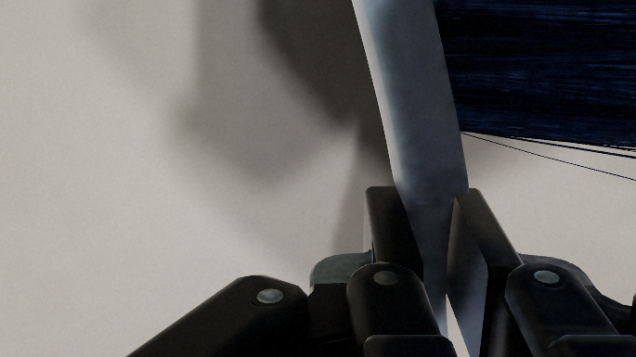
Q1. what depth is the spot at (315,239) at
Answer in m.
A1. 0.262

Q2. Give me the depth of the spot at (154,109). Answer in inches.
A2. 9.6

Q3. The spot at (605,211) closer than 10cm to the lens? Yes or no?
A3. no

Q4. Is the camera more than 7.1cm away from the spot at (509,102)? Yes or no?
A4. yes

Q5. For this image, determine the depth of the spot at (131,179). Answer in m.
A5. 0.252

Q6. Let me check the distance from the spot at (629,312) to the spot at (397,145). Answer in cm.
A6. 4.7

